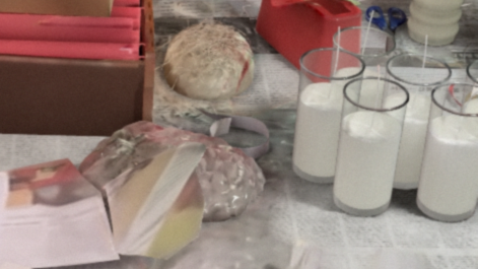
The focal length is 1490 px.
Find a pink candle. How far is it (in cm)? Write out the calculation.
Position in the image: (114, 26)
Edges: (53, 41), (54, 15)
Size in pixels = √((54 − 53)² + (41 − 15)²) = 26 px
Actual size ≈ 3.4 cm
Distance = focal length × actual size ÷ size in pixels = 1490 × 3.4 ÷ 26 = 194.8 cm
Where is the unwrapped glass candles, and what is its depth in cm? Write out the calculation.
Position in the image: (364, 119)
Edges: (363, 216), (379, 65)
Size in pixels = √((379 − 363)² + (216 − 65)²) = 152 px
Actual size ≈ 19.1 cm
Distance = focal length × actual size ÷ size in pixels = 1490 × 19.1 ÷ 152 = 187.2 cm
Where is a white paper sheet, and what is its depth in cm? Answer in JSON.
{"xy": [48, 228], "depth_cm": 178.1}
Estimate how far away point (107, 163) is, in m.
1.860
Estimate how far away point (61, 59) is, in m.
1.910
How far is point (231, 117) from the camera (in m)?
1.990
